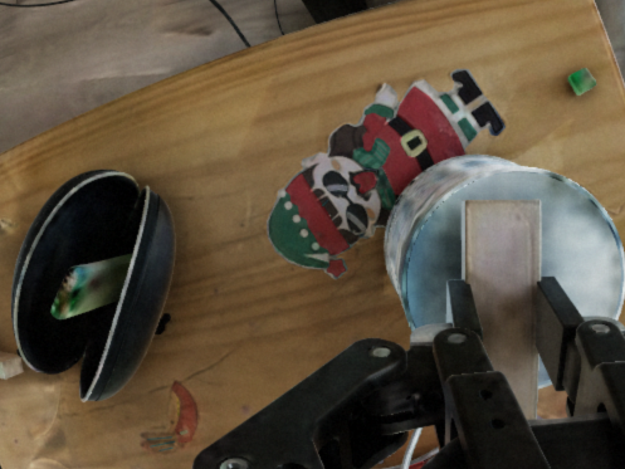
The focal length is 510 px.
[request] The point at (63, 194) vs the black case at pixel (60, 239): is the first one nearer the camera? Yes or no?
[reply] yes
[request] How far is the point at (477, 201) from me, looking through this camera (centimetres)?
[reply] Around 15.2 centimetres.
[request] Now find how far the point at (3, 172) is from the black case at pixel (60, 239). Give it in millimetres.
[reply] Just about 102 millimetres.
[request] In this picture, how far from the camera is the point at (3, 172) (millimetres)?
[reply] That's 385 millimetres.
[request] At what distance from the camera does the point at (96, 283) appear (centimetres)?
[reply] The point at (96, 283) sits about 30.5 centimetres away.
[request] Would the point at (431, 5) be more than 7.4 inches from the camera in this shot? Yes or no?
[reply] yes
